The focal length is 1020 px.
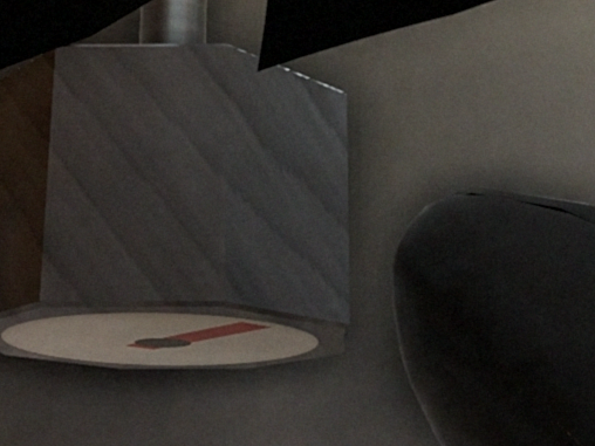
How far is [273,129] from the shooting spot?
2.57 inches

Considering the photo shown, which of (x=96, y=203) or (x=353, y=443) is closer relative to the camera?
(x=96, y=203)

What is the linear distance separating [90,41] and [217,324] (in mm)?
36

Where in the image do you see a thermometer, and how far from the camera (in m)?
(203, 240), 0.060 m

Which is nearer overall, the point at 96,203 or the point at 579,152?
the point at 96,203

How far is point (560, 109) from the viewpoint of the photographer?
0.09 m

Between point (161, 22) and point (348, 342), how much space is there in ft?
0.10

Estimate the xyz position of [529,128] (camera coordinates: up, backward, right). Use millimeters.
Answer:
(8, -89, 20)

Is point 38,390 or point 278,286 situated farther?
point 38,390

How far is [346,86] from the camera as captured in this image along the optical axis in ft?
0.29

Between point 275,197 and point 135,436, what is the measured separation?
0.114 ft

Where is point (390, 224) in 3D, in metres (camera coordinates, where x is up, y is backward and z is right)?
(0.000, -0.089, 0.008)

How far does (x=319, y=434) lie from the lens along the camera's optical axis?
0.09m

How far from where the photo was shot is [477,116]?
89 millimetres

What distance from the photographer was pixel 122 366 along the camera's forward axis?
0.273ft

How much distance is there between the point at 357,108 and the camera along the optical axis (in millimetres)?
89

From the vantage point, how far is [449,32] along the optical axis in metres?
0.09
